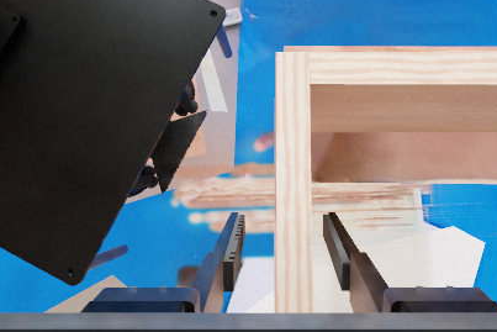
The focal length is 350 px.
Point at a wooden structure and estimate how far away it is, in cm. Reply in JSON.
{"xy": [448, 157], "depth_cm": 29.7}
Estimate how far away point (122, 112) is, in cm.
57.3
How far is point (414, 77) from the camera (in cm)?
15.6
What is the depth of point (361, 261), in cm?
12.5
